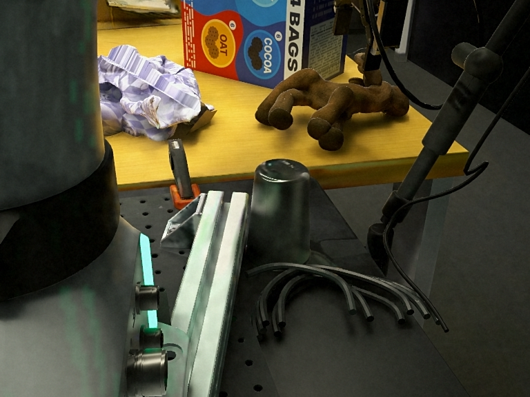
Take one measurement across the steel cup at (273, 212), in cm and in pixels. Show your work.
True span ≈ 5.4 cm
Endpoints: (250, 213), (309, 212)
Apparent span = √((309 − 250)² + (213 − 212)²) = 59 px
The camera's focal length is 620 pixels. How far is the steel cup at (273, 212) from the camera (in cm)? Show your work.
Distance from the camera = focal length × true span ÷ apparent span = 620 × 5.4 ÷ 59 = 56.7 cm
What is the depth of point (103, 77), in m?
0.824
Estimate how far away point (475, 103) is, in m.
0.564
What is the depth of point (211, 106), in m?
0.891
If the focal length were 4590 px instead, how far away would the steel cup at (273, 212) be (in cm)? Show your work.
Distance from the camera = focal length × true span ÷ apparent span = 4590 × 5.4 ÷ 59 = 420.1 cm
